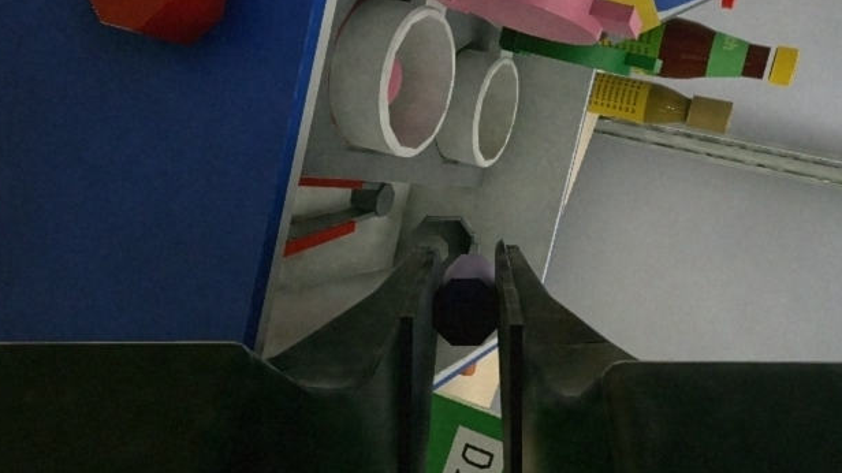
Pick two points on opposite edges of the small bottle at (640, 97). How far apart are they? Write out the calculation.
Physical size ≈ 4.0 cm
Endpoints: (635, 122), (644, 80)
Size in the image = √((644 − 635)² + (122 − 80)²) = 43 px
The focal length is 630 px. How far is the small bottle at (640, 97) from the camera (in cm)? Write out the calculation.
Depth = focal length × physical size / size in the image = 630 × 4.0 / 43 = 58.6 cm
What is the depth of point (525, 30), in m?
0.208
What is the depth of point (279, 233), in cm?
10.9
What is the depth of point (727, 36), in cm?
51.8
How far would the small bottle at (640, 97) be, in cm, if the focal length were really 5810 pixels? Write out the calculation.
Depth = focal length × physical size / size in the image = 5810 × 4.0 / 43 = 540.5 cm
